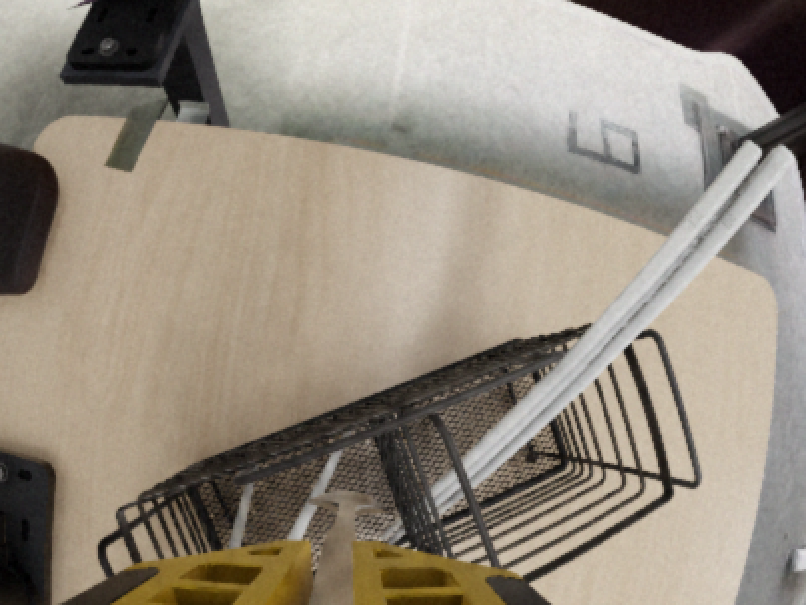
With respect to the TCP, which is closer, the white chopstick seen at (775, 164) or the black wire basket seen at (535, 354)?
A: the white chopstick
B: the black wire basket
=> B
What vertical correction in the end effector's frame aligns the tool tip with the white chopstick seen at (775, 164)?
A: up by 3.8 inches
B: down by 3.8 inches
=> A
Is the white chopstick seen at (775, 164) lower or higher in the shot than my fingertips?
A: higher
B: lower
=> A
